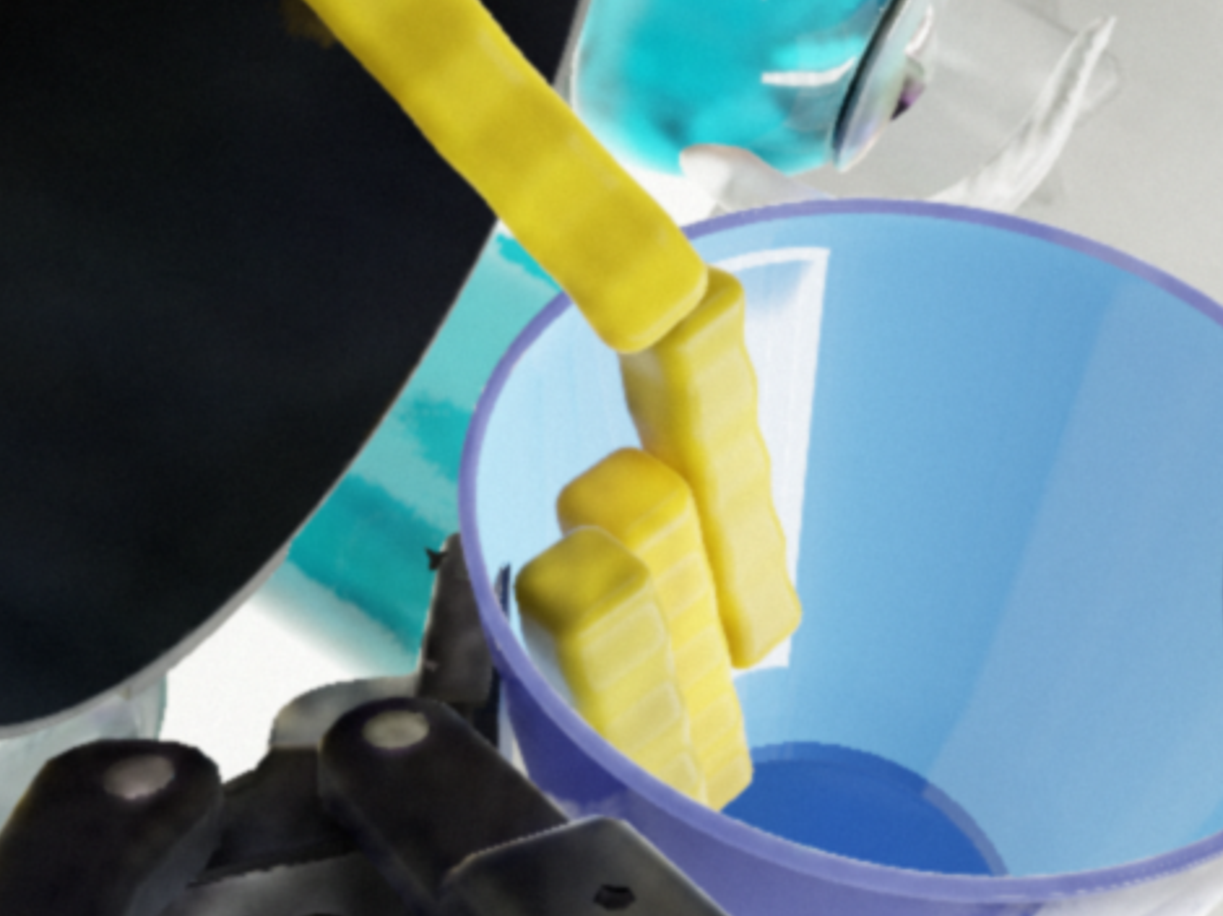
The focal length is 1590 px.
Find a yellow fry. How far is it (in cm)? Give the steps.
Position in the image: (591, 230)
Edges: (419, 128), (514, 44)
Apparent size = √((514 - 419)² + (128 - 44)²) = 127 px
True size ≈ 1.1 cm
Distance from the camera = focal length · true size / apparent size = 1590 · 1.1 / 127 = 13.8 cm
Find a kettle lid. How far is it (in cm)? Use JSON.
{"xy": [904, 27], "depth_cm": 43.1}
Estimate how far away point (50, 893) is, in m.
0.101
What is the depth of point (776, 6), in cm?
41.9
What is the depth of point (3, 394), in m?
0.191
